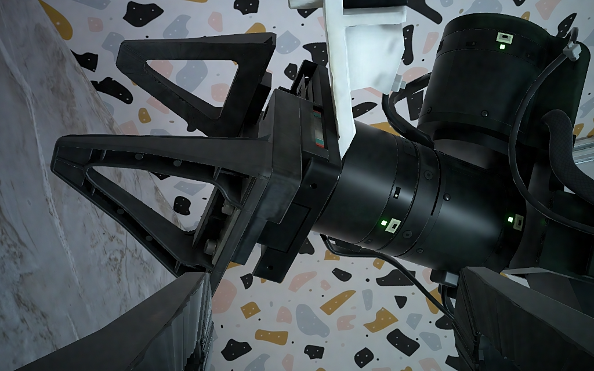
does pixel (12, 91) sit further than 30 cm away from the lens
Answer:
yes
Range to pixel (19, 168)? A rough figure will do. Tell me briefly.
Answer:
About 46 cm.
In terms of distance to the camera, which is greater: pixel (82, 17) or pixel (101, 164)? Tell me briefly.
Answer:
The more distant is pixel (82, 17).
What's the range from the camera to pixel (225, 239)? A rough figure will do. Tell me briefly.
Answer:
It's about 20 cm away.
